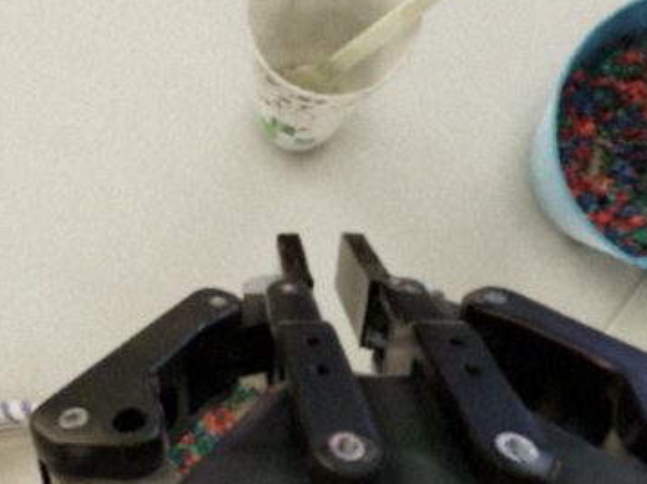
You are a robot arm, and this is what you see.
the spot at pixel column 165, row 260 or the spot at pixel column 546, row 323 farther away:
spot at pixel column 165, row 260
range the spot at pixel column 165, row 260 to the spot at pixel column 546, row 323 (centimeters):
26.8
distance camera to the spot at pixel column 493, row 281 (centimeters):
38.4
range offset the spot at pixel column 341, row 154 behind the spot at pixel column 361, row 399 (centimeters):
29.1
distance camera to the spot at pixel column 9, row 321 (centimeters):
30.5
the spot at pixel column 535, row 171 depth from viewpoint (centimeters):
38.3
